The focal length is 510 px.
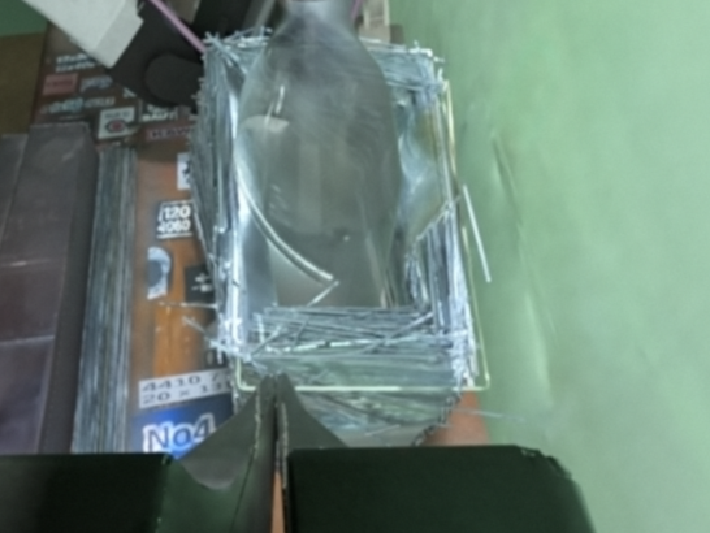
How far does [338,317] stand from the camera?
27.4cm

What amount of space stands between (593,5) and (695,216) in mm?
124

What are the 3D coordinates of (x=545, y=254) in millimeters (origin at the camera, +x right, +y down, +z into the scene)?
(111, 3, 337)

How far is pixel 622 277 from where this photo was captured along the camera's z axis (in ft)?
0.875

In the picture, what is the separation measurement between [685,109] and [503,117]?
16.4 cm

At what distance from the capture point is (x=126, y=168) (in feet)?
2.022

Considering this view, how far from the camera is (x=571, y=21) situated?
0.312 metres

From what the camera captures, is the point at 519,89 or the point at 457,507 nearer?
the point at 457,507

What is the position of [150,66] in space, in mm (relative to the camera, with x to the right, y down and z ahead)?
(-163, -141, 417)

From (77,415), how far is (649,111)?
0.444 m

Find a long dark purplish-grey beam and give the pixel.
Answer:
(25,399)

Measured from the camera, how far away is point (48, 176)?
533 millimetres

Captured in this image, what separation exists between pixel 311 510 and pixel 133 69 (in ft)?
1.488

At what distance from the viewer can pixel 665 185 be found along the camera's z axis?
0.796ft

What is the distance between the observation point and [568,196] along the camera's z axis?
0.313 m

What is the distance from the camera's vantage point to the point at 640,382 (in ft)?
0.825

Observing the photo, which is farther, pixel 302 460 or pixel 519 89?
pixel 519 89
